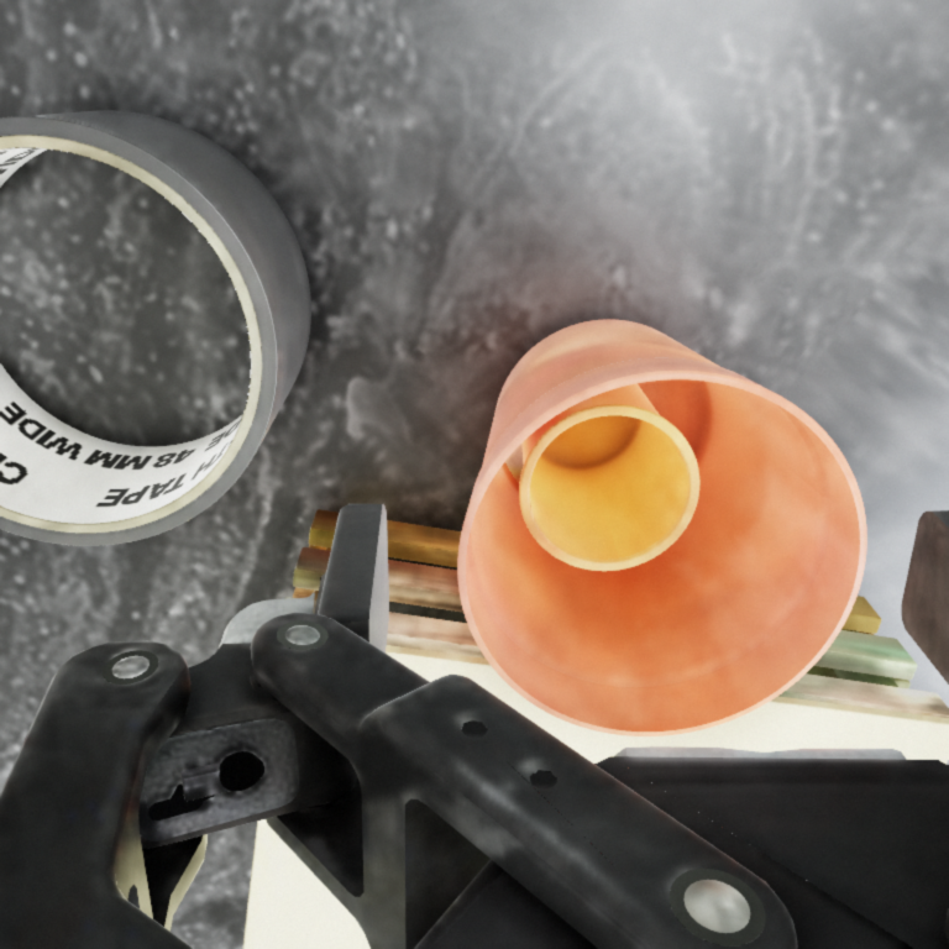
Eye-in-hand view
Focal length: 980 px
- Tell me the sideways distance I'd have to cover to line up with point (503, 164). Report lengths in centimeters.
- 2.0 cm left.
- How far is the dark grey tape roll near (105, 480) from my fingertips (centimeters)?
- 13.2 cm.
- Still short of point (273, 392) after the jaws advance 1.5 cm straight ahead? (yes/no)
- Yes.
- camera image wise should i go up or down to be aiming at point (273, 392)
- Up.
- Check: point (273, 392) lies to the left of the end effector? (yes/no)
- Yes.
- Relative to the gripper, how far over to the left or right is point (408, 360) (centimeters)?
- 4.4 cm left.
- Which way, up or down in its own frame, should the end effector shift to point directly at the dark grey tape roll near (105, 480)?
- Down.
